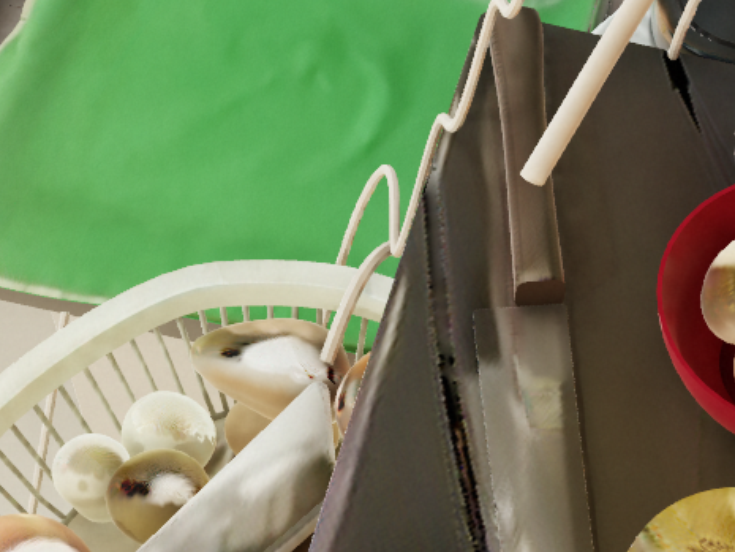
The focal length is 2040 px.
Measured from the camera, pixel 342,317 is 978 mm away.
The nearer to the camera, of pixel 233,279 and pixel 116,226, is pixel 233,279.
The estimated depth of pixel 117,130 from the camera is 1268 mm.
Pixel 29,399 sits 1004 mm from the camera.
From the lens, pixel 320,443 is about 948 mm away.
